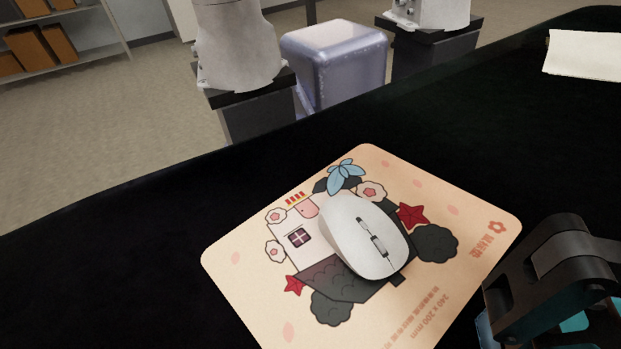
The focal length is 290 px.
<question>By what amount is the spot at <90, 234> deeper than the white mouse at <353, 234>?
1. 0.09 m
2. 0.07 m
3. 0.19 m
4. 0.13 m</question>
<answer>2</answer>
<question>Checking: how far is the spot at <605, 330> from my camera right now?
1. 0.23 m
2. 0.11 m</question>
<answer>2</answer>
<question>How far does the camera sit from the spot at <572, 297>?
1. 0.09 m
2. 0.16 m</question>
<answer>1</answer>
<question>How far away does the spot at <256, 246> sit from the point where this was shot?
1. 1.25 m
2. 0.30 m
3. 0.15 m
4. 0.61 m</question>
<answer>2</answer>
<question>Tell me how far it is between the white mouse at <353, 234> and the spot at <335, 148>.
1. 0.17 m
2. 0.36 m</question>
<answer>1</answer>
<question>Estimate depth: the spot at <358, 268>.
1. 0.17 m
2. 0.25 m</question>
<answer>2</answer>
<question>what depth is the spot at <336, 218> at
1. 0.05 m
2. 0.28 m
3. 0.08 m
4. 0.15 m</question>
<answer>2</answer>
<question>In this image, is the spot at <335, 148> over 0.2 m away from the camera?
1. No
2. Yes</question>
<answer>2</answer>
